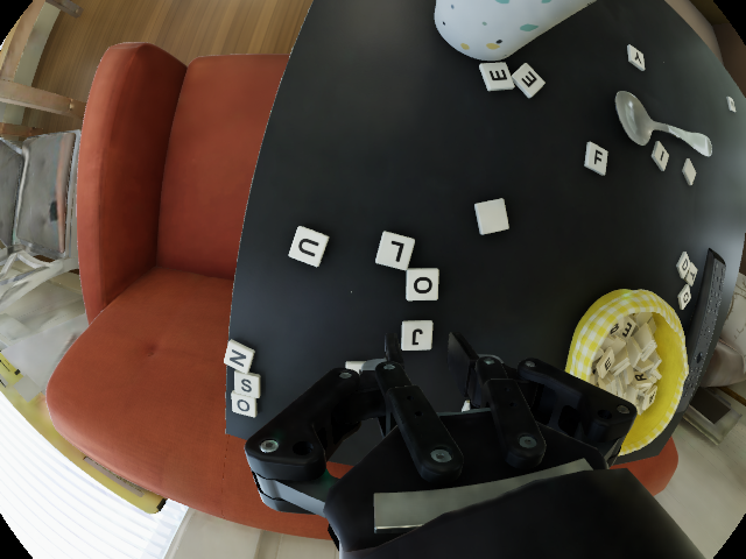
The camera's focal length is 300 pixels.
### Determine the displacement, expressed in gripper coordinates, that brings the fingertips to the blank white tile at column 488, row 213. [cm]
4.0 centimetres to the right / 7.7 centimetres up / 1.4 centimetres forward.

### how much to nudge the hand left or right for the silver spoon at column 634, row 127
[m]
0.176 metres to the right.

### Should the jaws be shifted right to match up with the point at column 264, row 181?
No.

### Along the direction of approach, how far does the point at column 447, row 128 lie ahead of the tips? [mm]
Approximately 19 millimetres.

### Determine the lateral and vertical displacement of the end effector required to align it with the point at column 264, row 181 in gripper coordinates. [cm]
9.2 centimetres to the left / 9.6 centimetres up.

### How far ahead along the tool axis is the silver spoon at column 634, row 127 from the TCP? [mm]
Approximately 16 millimetres.

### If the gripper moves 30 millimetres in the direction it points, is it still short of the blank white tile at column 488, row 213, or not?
No.

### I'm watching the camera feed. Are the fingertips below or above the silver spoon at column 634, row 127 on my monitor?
Below.

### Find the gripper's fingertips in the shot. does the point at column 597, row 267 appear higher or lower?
Higher.

